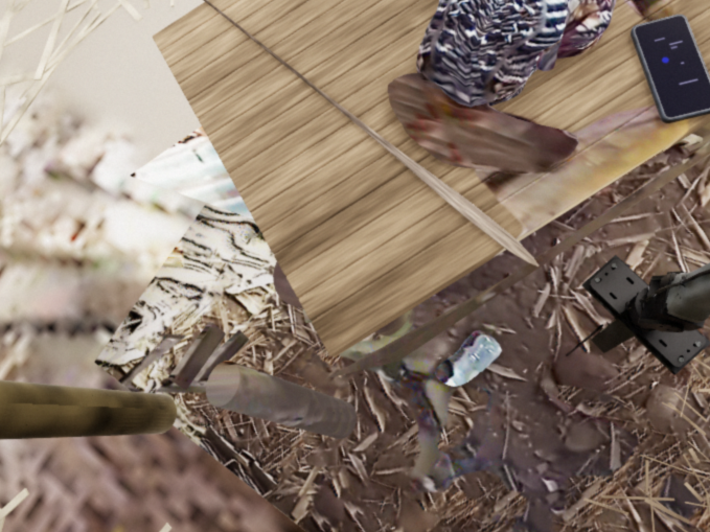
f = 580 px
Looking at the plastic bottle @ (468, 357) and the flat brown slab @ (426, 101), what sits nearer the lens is the flat brown slab.
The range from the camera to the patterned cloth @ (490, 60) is 84 cm.
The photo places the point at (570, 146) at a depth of 85 cm.
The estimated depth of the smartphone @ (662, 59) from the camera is 85 cm.
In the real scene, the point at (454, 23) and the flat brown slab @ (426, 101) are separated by 12 cm, point to point.
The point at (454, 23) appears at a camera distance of 84 cm.
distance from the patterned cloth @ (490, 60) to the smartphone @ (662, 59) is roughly 26 cm
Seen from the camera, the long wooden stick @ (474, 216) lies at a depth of 85 cm.
